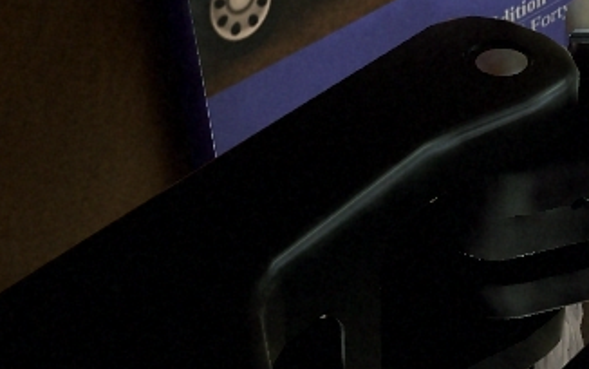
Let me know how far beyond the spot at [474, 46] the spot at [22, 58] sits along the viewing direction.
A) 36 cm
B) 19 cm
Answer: B)
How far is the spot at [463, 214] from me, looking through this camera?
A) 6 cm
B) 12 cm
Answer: B)
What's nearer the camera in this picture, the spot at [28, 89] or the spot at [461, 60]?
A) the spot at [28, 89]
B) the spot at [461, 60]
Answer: B)
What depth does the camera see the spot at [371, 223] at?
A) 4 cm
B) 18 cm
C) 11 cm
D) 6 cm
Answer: C)
